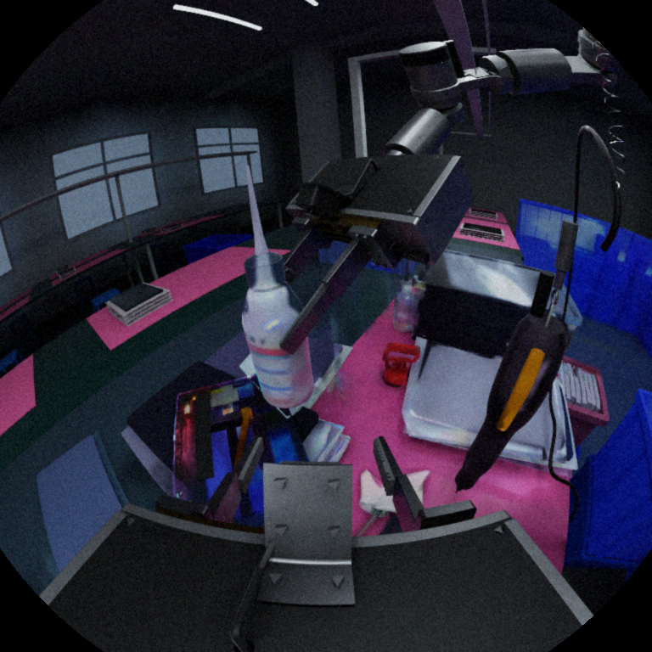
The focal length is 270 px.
[request] point (191, 542) further from lens than the squeeze bottle at (272, 370)
[reply] No.
[request] Estimate the distance that separates the flat rectangular sheet at (120, 491) and the squeeze bottle at (272, 370).
[reply] Approximately 35.7 cm.
[request] Estimate the distance between the camera and point (473, 230).
[reply] Approximately 135.8 cm.
[request] Measure point (429, 311) to point (191, 542), straight line.
[reply] Approximately 52.6 cm.
[request] Would you say the flat rectangular sheet at (120, 491) lies more than 69 cm from where the camera is?
[reply] No.
[request] Work out how much farther point (156, 433) lies from the camera than point (379, 161) does.
[reply] Approximately 9.6 cm.
[request] How far from the camera would you say point (434, 485) is?
[reply] Approximately 29.3 cm.
